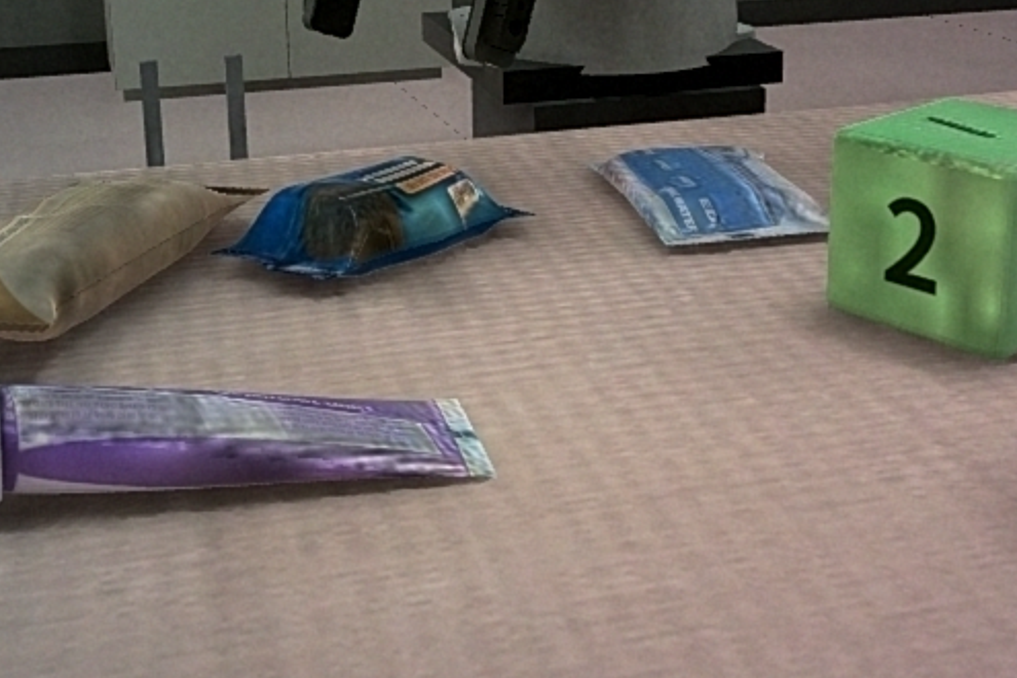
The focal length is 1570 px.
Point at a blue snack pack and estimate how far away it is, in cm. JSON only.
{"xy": [381, 212], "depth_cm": 60.1}
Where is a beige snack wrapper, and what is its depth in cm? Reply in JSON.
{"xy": [48, 249], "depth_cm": 52.5}
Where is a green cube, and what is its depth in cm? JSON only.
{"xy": [923, 204], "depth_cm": 51.3}
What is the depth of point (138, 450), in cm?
41.1
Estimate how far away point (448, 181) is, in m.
0.63
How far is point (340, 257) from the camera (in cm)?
58.2
